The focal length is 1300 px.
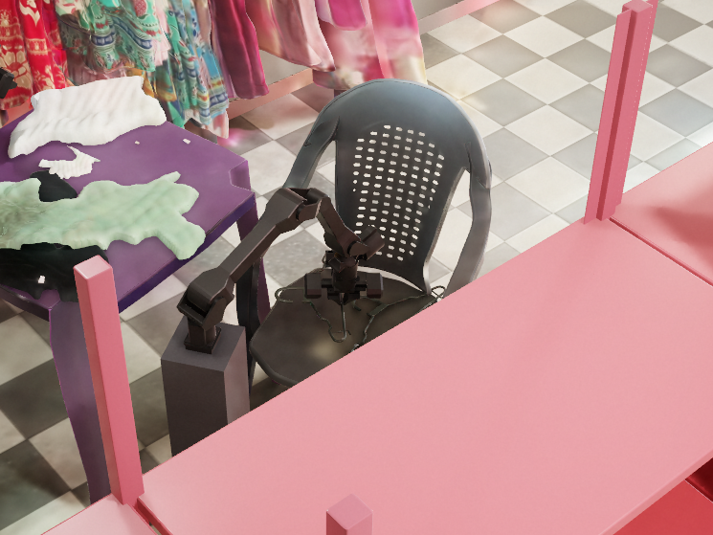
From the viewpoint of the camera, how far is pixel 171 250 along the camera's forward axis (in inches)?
117.40

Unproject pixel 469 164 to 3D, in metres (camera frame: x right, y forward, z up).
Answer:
(0.279, 3.215, 0.255)

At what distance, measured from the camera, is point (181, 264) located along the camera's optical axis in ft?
9.844

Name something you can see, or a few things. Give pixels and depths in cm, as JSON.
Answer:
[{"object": "dark grey plastic chair", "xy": [369, 99], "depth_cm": 327.6}, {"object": "mint green garment", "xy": [147, 203], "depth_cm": 308.6}, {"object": "hanger", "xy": [306, 300], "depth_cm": 317.2}, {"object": "white garment", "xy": [126, 103], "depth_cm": 336.1}]

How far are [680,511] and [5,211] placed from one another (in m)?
1.693

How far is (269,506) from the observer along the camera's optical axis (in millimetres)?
1649

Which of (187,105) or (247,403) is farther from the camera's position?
(187,105)

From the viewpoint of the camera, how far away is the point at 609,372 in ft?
6.031

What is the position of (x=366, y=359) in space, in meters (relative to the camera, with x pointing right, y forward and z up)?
(0.014, 1.851, -0.131)

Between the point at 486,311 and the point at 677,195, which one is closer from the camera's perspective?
the point at 486,311

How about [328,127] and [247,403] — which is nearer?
[247,403]

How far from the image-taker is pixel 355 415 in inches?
69.64

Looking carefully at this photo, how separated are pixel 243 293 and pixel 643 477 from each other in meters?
1.602

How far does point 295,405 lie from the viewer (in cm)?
178.2

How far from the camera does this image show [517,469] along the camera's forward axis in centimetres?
170.2

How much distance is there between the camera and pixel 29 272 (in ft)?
9.523

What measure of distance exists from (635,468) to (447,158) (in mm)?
1639

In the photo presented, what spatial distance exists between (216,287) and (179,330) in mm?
180
